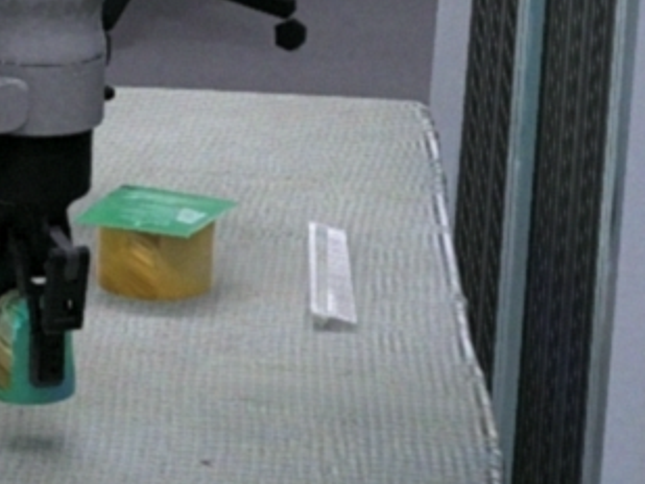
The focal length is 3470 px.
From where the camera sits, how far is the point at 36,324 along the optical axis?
7.231ft

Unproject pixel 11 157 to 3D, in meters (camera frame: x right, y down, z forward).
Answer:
(-0.195, -0.053, 2.176)

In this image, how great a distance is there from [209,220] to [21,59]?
0.443 m

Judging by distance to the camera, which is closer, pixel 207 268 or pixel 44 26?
pixel 44 26

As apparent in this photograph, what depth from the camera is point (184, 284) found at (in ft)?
8.410

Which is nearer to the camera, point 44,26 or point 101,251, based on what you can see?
point 44,26

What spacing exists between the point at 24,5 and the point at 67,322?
206 mm

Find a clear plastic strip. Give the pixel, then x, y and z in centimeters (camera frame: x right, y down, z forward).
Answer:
(332, 299), at (0.8, 4.2, 255.6)

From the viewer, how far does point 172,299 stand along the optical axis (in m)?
2.562

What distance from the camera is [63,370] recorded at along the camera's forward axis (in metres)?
2.231

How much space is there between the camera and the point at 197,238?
8.396 ft

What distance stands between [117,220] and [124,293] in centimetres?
5.5

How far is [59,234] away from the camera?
86.24 inches

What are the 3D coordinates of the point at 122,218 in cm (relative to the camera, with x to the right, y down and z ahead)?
(-14.8, -1.8, 255.9)

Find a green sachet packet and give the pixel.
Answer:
[132,213]

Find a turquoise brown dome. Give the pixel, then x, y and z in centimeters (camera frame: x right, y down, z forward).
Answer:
(11, 364), at (-20.0, 7.9, 223.0)

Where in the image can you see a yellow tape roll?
(174,270)

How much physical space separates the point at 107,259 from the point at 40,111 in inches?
16.54

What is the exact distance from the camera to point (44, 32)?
2.147 meters

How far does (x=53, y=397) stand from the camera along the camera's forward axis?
223.8cm
